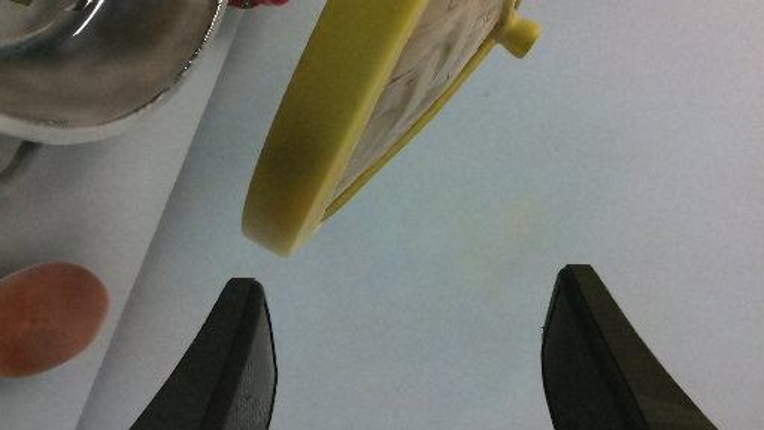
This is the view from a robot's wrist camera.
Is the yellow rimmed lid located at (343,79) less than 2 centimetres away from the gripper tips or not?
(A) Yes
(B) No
(B) No

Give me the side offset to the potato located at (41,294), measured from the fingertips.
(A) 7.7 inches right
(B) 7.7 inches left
(B) 7.7 inches left

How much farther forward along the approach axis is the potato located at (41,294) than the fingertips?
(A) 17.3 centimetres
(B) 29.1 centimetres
(A) 17.3 centimetres

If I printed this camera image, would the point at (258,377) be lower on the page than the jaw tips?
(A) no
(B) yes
(B) yes

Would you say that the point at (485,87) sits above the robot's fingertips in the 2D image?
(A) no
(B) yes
(B) yes

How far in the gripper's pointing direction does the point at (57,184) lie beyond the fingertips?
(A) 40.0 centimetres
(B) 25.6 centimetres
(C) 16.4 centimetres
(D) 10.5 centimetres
(B) 25.6 centimetres

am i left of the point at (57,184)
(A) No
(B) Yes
(A) No

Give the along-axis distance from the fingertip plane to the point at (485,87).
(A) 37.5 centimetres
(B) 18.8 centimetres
(A) 37.5 centimetres

